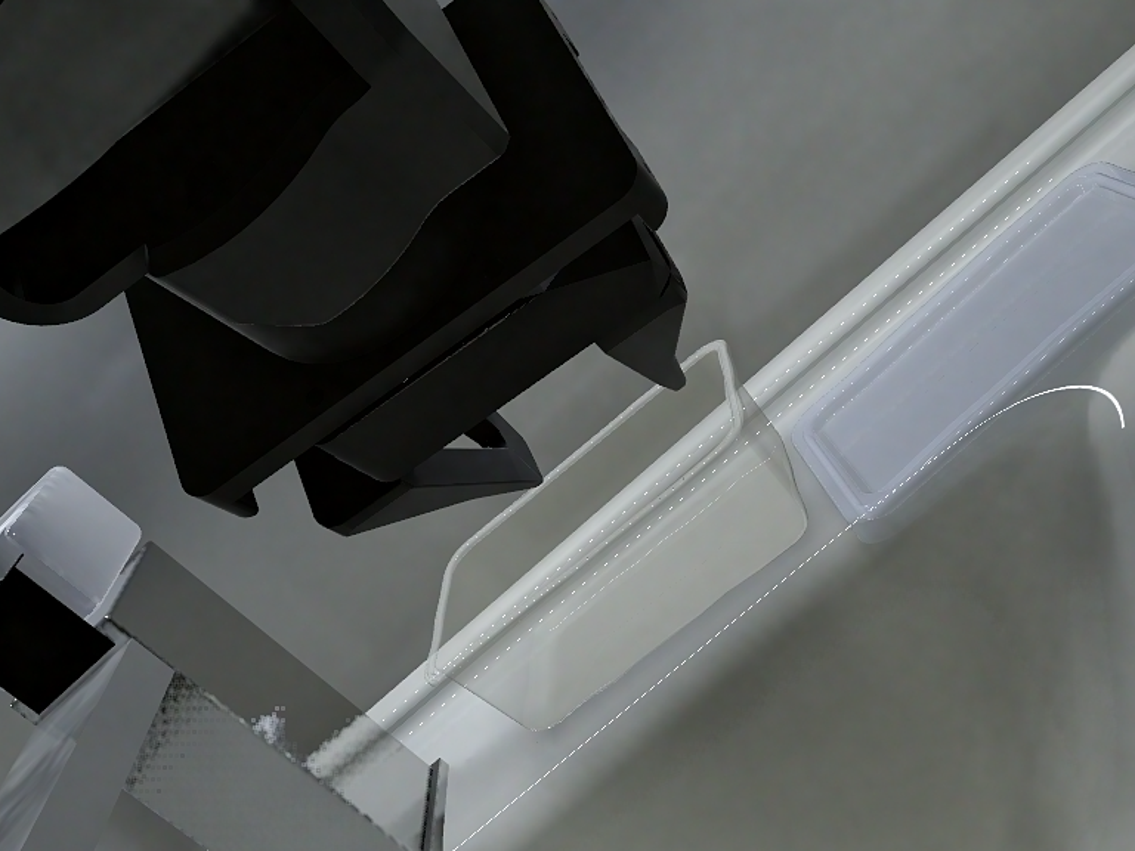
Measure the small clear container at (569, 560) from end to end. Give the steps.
Real size ≈ 12.9 cm
Edge pixels: (458, 684), (772, 425)
Apparent size = √((772 - 458)² + (684 - 425)²) = 407 px
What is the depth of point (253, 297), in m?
0.210
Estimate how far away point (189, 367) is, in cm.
26.0
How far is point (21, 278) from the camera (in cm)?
20.5
